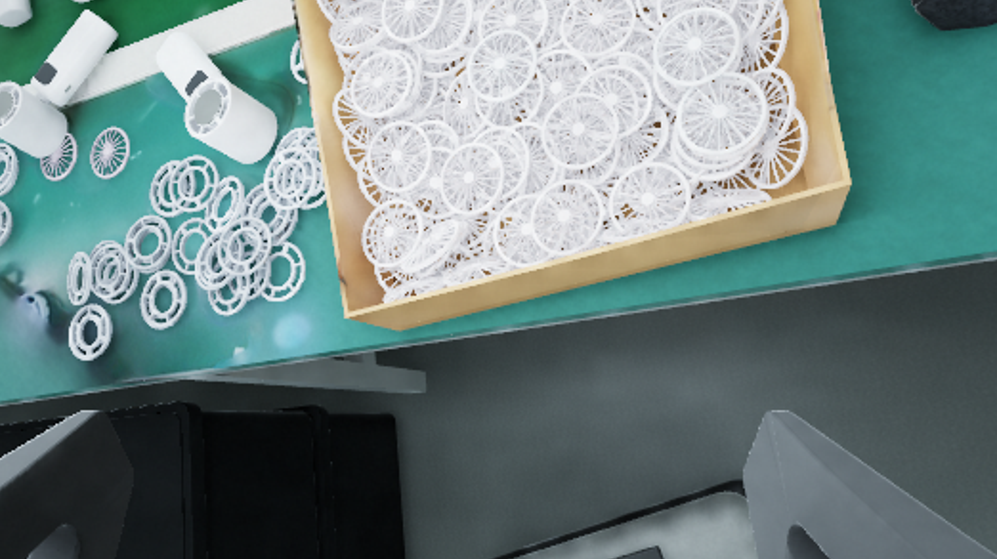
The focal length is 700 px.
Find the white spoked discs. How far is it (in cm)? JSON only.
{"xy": [501, 107], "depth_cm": 49.8}
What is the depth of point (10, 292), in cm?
73.5
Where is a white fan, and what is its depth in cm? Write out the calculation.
Position in the image: (214, 111)
Endpoints: (187, 128), (229, 82)
Size in pixels = √((229 - 187)² + (128 - 82)²) = 62 px
True size ≈ 5.5 cm
Depth = focal length × true size / size in pixels = 700 × 5.5 / 62 = 62.1 cm
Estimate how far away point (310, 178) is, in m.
0.575
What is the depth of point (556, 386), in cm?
126.4
